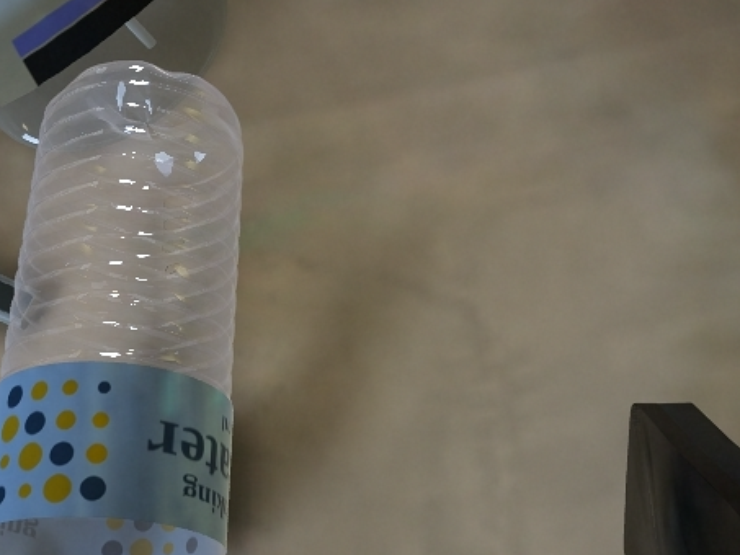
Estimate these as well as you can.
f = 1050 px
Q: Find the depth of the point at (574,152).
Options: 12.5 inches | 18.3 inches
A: 12.5 inches
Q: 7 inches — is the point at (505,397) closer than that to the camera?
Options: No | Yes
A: No
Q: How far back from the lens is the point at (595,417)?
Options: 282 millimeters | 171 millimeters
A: 282 millimeters
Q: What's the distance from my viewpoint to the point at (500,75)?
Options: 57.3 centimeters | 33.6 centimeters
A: 33.6 centimeters
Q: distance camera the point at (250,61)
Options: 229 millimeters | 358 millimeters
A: 358 millimeters
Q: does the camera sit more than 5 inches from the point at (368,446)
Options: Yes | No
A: Yes
